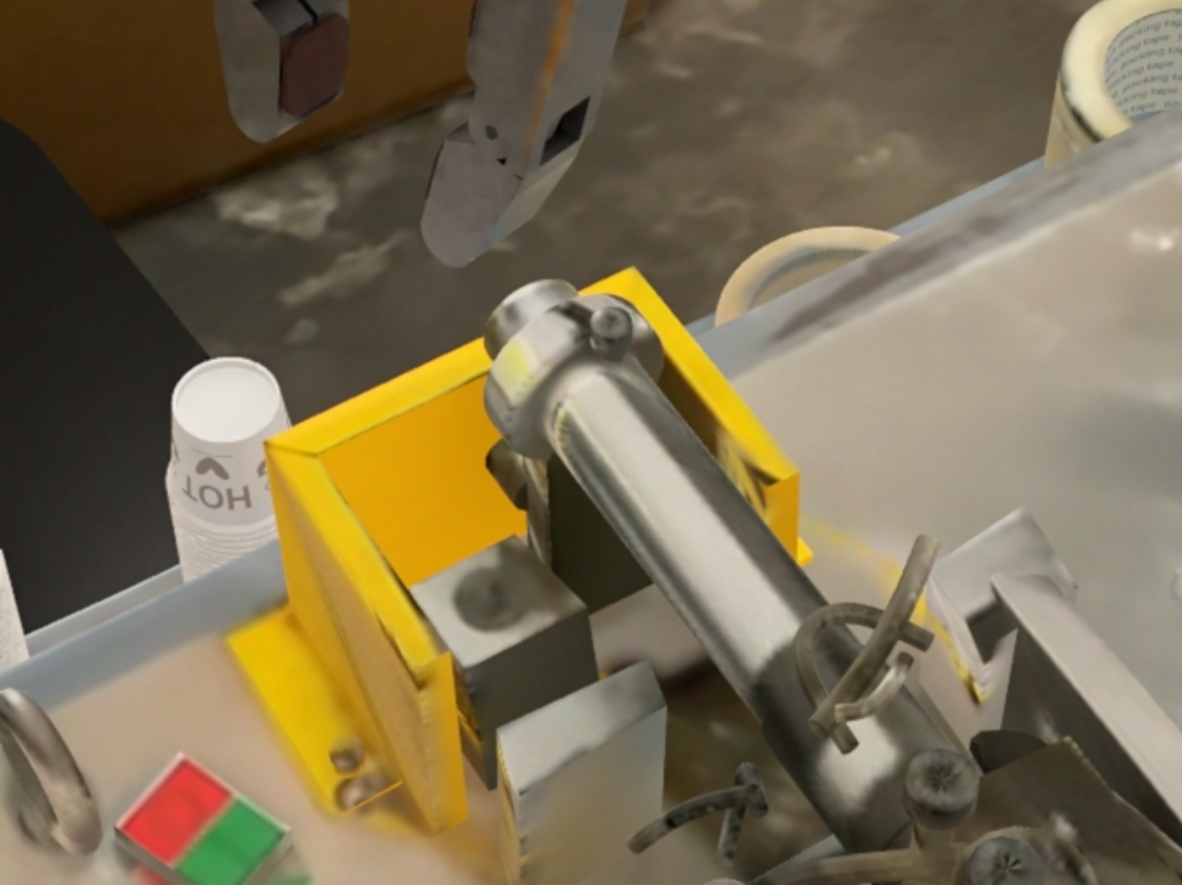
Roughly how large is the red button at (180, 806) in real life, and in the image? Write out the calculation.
Real span ≈ 2.3 cm
Endpoints: (151, 846), (202, 778)
Span in pixels = √((202 − 151)² + (846 − 778)²) = 85 px
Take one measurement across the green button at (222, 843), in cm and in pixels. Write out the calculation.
Real span ≈ 1.7 cm
Endpoints: (204, 830), (252, 867)
Span in pixels = √((252 − 204)² + (867 − 830)²) = 61 px
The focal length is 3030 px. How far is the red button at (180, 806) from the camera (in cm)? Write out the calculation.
Depth = focal length × real span ÷ span in pixels = 3030 × 2.3 ÷ 85 = 82.0 cm
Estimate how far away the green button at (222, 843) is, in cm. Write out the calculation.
Depth = focal length × real span ÷ span in pixels = 3030 × 1.7 ÷ 61 = 84.4 cm
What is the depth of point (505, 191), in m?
0.921
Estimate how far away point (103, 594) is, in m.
1.593
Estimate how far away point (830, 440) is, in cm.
92.0
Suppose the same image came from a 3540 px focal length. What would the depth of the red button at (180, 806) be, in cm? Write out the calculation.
Depth = focal length × real span ÷ span in pixels = 3540 × 2.3 ÷ 85 = 95.8 cm
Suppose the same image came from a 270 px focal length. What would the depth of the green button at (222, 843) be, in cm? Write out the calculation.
Depth = focal length × real span ÷ span in pixels = 270 × 1.7 ÷ 61 = 7.5 cm
